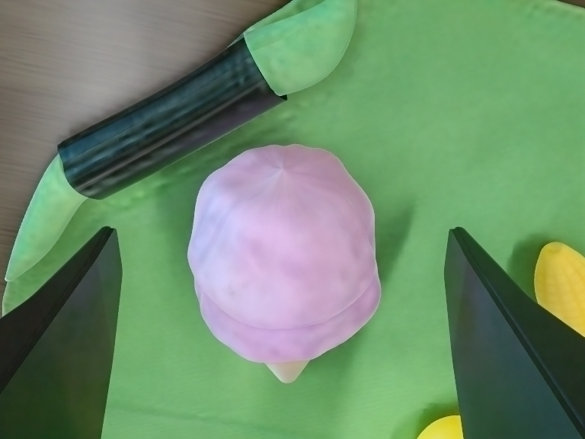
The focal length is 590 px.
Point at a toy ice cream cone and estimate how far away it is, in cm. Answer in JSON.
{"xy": [263, 289], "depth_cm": 10.1}
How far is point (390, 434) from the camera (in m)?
0.195
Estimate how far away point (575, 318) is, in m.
0.140
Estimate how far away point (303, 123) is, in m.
0.128
